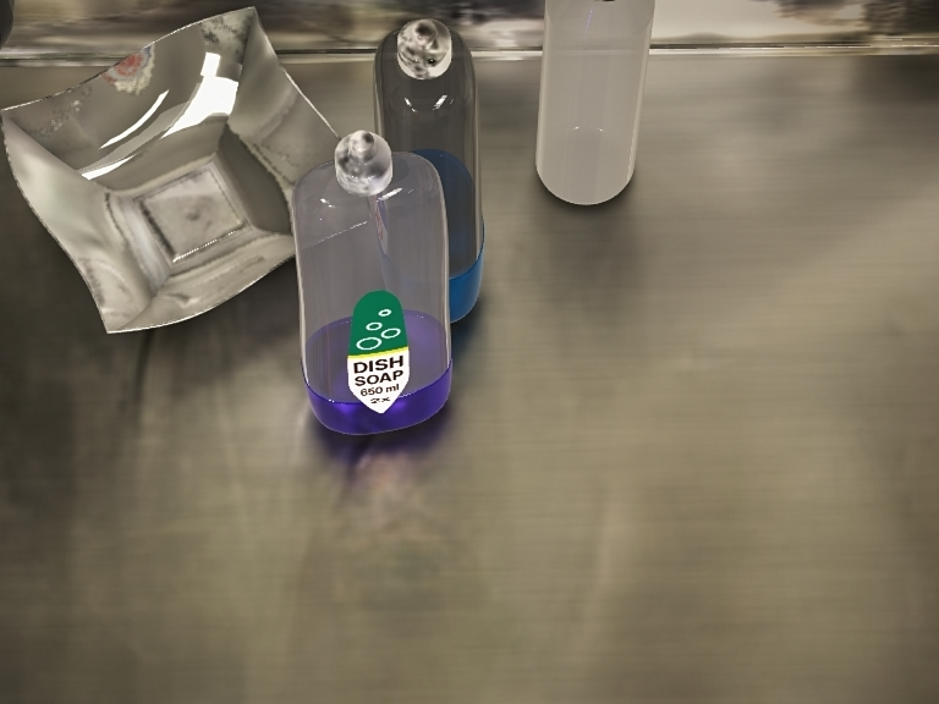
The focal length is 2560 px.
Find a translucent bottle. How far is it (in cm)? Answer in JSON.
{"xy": [596, 53], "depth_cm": 139.9}
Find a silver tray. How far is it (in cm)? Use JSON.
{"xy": [230, 144], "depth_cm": 157.3}
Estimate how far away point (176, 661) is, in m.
1.427
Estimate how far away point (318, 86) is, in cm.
159.7
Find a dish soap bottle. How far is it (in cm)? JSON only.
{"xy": [347, 242], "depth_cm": 129.3}
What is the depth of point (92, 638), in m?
1.435
